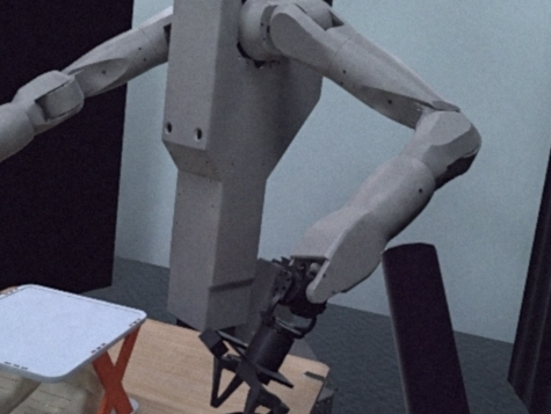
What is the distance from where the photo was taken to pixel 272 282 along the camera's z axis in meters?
1.71

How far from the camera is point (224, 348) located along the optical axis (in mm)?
840

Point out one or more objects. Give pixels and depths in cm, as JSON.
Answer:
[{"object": "white shoe rack", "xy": [34, 316], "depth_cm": 91.3}]

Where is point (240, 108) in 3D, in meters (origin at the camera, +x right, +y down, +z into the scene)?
(-0.082, -0.234, 1.414)

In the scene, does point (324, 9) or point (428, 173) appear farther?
point (324, 9)

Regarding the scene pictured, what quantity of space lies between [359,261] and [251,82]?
2.136ft

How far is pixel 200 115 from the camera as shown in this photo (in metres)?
1.37

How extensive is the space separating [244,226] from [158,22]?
22.63 inches

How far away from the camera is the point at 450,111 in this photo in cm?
110.6

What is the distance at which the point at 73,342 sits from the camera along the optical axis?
84.4 cm

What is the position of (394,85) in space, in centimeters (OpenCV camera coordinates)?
(23.0, -23.5, 116.5)

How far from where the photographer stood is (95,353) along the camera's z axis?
82.1cm

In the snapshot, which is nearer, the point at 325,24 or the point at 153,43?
the point at 325,24

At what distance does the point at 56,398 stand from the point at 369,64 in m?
0.82

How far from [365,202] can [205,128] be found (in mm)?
523

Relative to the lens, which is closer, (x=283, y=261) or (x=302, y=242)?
(x=302, y=242)

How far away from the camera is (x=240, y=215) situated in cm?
149.2

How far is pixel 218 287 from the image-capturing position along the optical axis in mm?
1498
